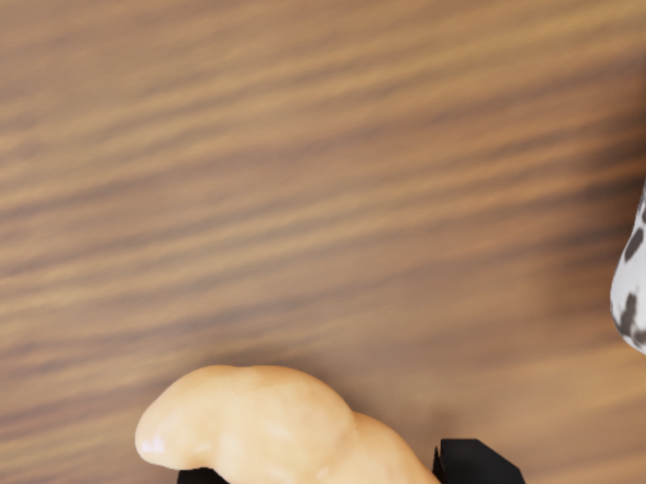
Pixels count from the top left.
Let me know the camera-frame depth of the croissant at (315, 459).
0.110 m
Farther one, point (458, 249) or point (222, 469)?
Point (458, 249)
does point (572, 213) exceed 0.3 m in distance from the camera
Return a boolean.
False
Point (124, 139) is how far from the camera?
0.124 m
